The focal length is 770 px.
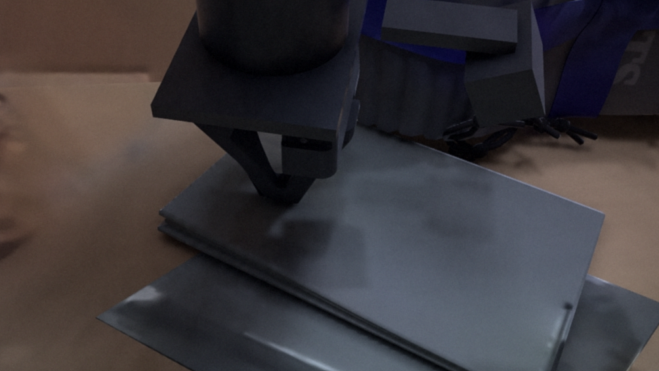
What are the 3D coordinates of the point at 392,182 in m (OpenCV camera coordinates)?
(0.032, -0.001, 0.389)

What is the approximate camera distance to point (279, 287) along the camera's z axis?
1.060 ft

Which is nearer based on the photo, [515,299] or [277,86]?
[277,86]

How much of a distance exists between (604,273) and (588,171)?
0.088 meters

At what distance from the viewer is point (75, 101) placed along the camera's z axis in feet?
1.486

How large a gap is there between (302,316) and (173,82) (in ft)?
0.361

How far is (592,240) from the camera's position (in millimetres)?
359

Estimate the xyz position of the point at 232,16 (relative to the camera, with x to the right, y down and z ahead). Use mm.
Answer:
(-33, -57, 260)

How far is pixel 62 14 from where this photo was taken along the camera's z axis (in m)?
0.447

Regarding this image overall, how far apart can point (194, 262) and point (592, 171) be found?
0.228 m

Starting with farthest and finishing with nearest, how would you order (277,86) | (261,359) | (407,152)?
(407,152) > (261,359) > (277,86)

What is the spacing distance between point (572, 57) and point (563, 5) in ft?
0.172

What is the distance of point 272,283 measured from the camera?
1.066 ft

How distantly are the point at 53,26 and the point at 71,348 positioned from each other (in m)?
0.228

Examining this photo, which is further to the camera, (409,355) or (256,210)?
(256,210)

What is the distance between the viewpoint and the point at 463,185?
0.392m

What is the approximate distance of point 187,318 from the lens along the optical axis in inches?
12.25

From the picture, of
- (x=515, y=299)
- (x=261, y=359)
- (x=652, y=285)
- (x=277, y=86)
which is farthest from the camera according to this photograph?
(x=652, y=285)

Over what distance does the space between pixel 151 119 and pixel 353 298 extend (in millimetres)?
191

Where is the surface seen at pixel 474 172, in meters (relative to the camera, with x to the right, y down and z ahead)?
(0.077, -0.007, 0.404)

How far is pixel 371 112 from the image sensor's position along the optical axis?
0.424 m

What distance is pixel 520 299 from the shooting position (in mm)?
321

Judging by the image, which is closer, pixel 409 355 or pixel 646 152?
pixel 409 355
